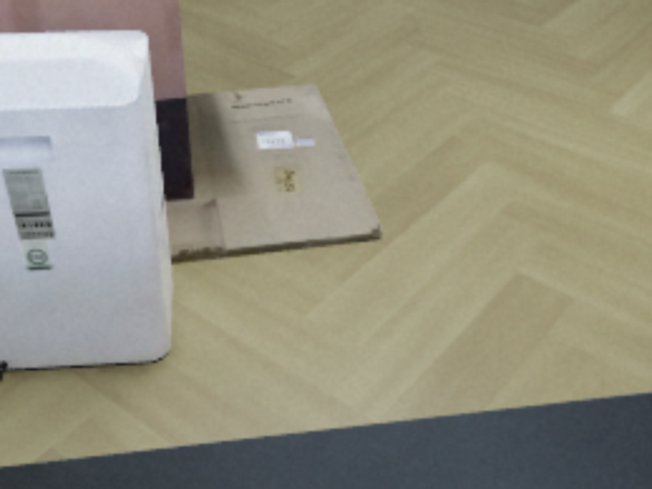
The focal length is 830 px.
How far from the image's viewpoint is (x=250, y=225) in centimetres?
168.7

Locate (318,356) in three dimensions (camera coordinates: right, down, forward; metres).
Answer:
(-0.014, 0.194, 1.440)

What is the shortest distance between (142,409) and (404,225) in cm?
68.7

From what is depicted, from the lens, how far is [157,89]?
1582mm

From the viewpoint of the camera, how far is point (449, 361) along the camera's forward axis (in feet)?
4.734

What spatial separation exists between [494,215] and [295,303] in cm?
50.6

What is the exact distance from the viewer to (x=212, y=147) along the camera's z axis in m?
1.914

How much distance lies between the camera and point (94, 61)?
3.924 feet

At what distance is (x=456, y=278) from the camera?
1.616 meters

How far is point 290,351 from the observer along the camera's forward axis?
1447 millimetres

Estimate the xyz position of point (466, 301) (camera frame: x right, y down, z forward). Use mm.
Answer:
(261, 106, 1566)

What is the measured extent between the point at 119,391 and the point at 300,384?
300 millimetres

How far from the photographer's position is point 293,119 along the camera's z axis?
2024mm

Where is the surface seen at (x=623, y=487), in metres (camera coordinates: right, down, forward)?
(0.125, 0.102, 0.356)

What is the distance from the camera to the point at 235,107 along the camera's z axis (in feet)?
6.770

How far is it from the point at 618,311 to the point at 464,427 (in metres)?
1.274

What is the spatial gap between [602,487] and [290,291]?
1.228m

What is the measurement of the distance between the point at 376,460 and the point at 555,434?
0.082m
